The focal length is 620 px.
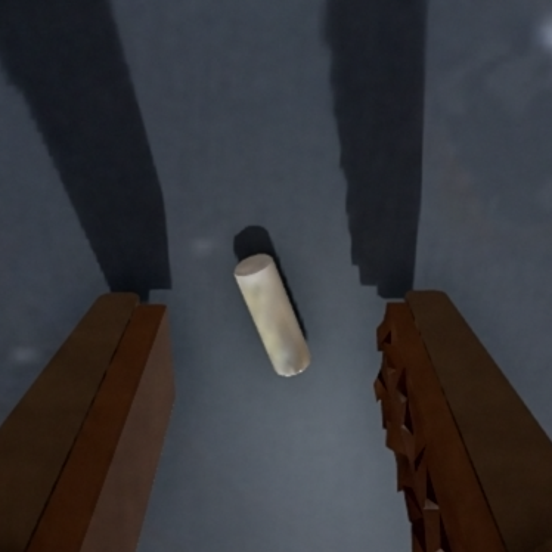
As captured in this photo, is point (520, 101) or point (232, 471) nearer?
point (520, 101)

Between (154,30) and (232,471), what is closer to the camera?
(154,30)

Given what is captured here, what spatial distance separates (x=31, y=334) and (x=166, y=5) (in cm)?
4.4

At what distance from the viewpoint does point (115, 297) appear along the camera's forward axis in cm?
6.5

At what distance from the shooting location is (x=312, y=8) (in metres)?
0.062

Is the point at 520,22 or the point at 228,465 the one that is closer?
the point at 520,22

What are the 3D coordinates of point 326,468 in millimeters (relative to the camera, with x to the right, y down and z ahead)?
(7, 27, 89)

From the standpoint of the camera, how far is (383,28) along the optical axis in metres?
0.063

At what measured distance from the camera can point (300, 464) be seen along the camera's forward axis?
3.47 inches

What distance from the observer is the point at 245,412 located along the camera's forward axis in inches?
3.32

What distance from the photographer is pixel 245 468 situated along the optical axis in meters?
0.089

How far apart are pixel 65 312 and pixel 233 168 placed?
0.028m

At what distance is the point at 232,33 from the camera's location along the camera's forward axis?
0.208ft

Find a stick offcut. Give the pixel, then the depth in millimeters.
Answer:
[267,307], 72 millimeters

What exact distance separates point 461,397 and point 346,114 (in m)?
0.033

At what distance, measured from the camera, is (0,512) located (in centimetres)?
3.9

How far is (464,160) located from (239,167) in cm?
2.5

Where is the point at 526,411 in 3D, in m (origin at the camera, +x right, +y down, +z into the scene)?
(0.019, 0.010, 0.048)
